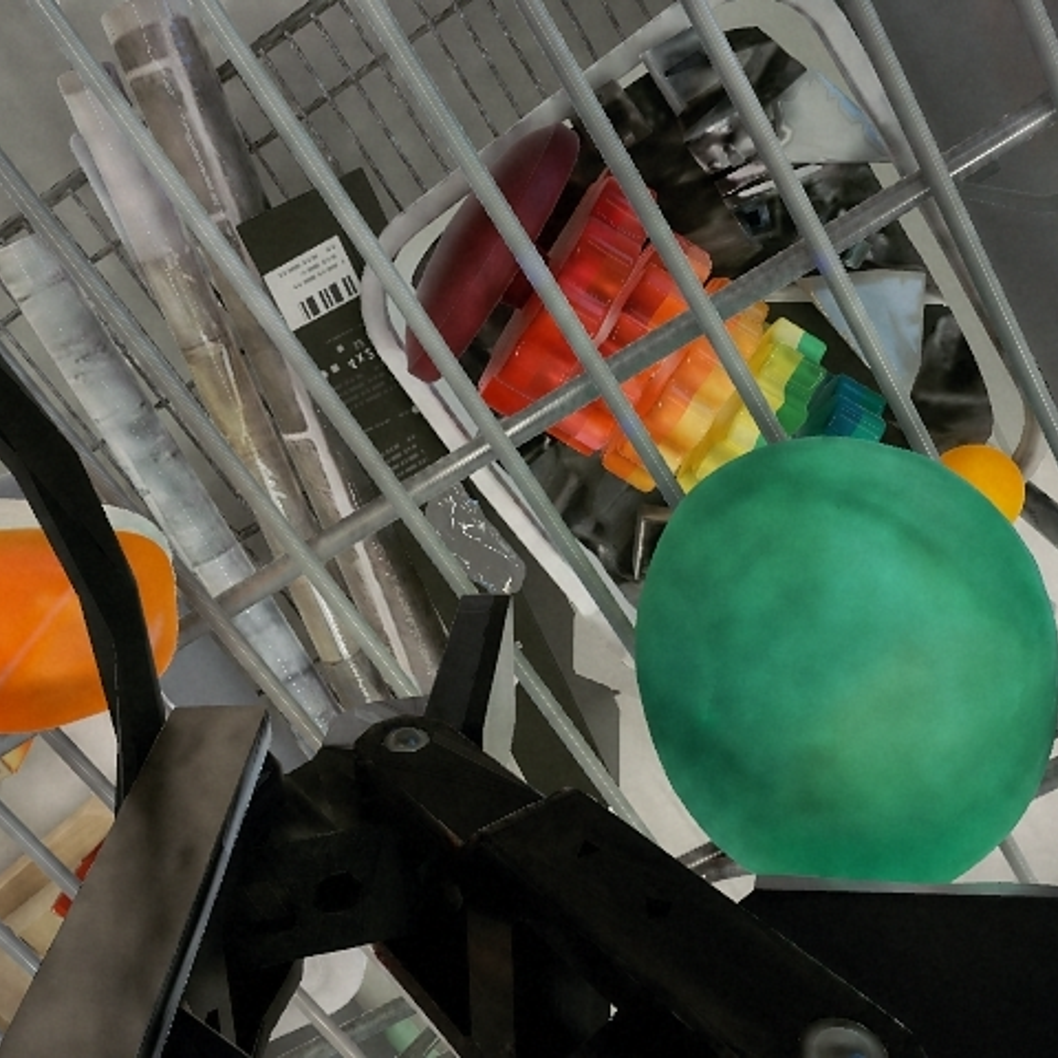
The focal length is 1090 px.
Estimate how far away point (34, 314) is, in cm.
70.2
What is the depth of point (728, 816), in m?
0.144
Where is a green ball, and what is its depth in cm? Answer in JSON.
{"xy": [884, 622], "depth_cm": 12.9}
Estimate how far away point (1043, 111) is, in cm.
16.4
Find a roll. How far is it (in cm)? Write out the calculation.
Position in the image: (106, 389)
Opposite edges: (98, 429), (147, 398)
Size in pixels = √((147 − 98)² + (429 − 398)²) = 58 px
Real size ≈ 3.8 cm
Distance from the camera = focal length × real size / size in pixels = 1090 × 3.8 / 58 = 71.4 cm
